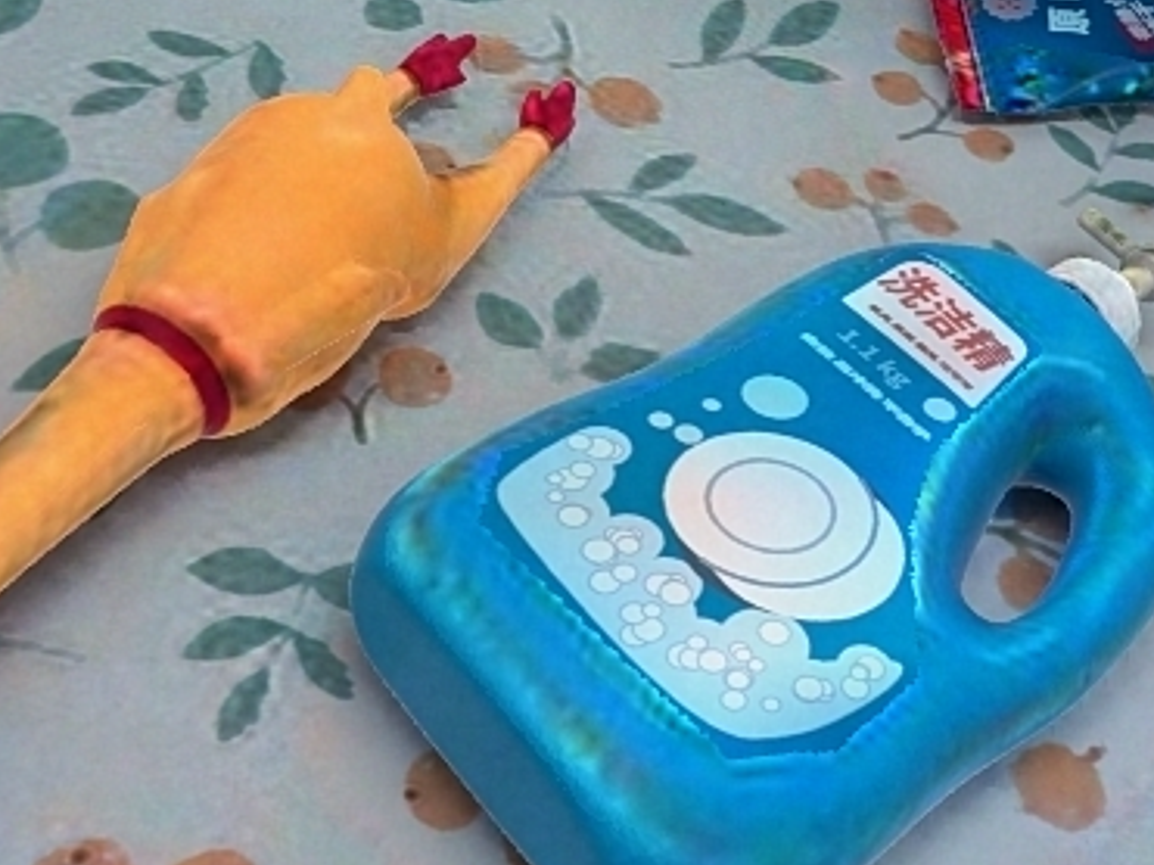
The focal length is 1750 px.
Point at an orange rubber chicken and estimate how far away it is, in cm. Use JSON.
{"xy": [253, 300], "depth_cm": 45.6}
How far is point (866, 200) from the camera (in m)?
0.623
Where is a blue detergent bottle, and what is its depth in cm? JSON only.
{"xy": [657, 558], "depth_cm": 40.9}
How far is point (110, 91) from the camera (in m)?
0.581
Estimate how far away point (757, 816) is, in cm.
36.9
